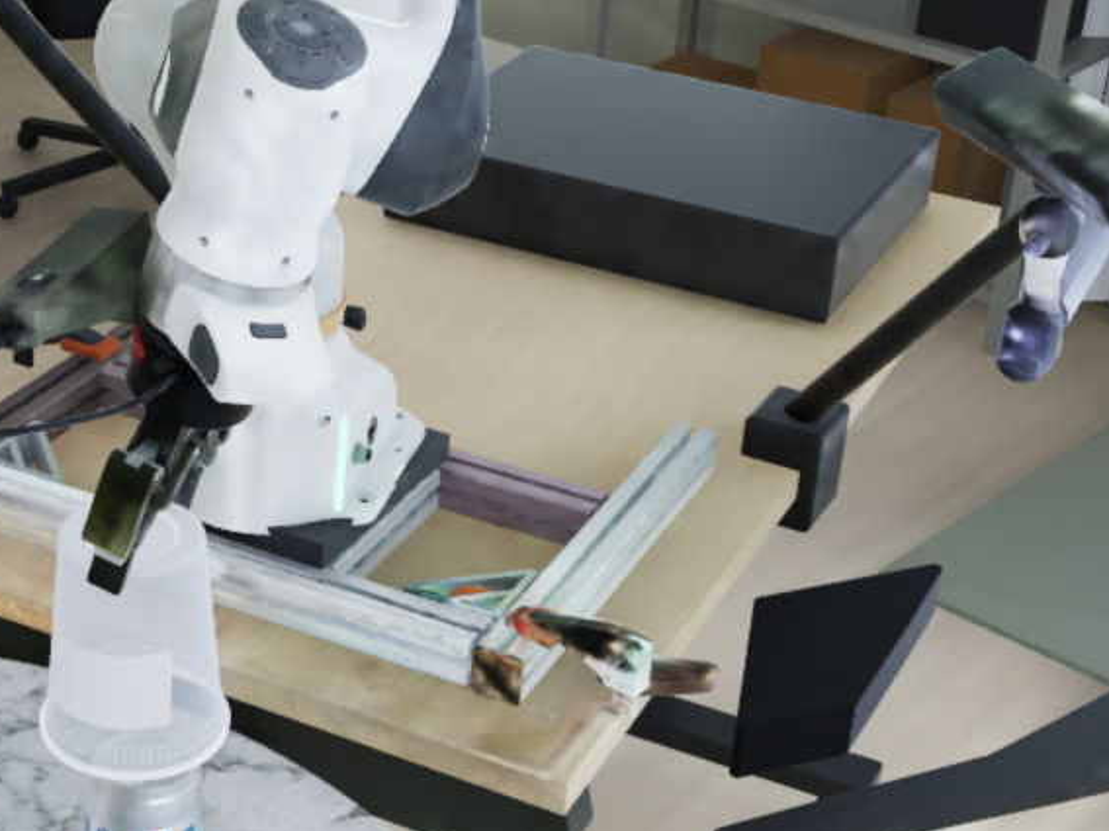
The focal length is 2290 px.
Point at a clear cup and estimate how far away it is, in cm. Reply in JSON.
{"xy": [151, 679], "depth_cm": 133.6}
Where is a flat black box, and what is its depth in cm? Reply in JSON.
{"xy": [634, 157], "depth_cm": 231.4}
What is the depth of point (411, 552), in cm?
178.9
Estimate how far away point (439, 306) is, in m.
2.194
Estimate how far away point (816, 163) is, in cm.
232.5
